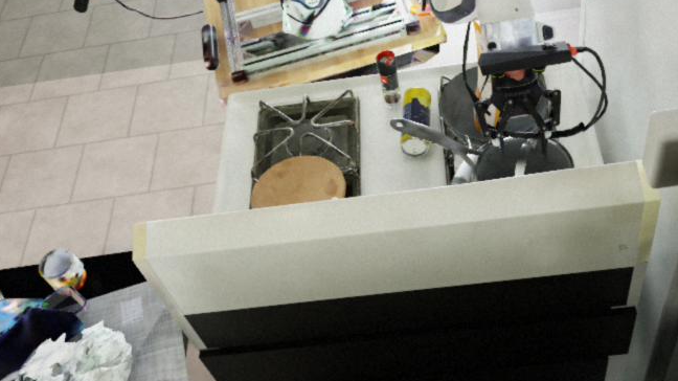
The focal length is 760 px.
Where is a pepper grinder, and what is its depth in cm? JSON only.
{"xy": [388, 66], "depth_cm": 151.8}
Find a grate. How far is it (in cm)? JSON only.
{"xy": [352, 95], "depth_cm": 161.9}
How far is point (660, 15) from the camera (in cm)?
105.1
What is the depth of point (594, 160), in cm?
142.2
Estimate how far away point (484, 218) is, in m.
1.07
